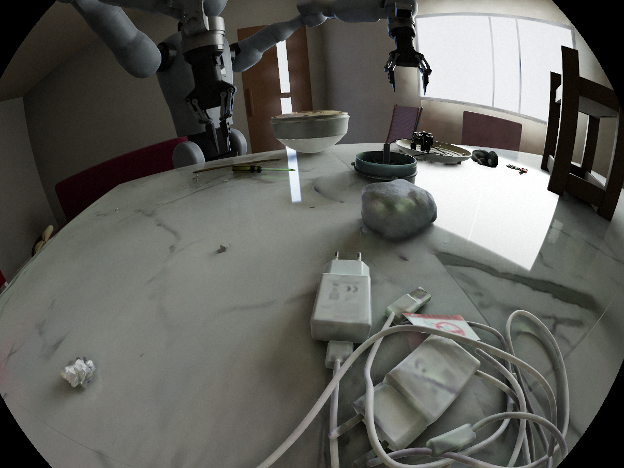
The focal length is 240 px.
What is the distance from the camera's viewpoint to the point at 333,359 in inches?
4.23

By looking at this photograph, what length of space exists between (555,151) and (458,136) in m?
1.606

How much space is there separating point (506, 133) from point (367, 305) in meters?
1.504

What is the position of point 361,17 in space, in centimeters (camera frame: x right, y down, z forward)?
(15.7, -65.8, 49.2)

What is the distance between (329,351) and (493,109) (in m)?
2.034

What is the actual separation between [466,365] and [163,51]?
86.1 cm

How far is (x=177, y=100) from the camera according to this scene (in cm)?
58.8

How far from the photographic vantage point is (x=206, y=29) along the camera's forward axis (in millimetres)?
237

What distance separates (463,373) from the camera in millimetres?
83

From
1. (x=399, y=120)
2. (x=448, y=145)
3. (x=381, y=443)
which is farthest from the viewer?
(x=399, y=120)

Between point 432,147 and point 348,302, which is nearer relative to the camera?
point 348,302

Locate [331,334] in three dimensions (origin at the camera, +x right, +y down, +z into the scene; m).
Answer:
(0.012, 0.057, 0.125)

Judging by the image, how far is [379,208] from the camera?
210 millimetres

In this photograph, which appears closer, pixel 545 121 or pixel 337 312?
pixel 337 312

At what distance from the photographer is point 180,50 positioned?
47.4 centimetres

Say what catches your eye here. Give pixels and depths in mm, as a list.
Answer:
- white charger plug (339,312): 126 mm
- grey plastic round cap (372,166): 345 mm
- black heating element (428,140): 472 mm
- brown wooden stand (558,160): 286 mm

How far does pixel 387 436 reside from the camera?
6.7 centimetres

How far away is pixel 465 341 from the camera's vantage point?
0.082 m
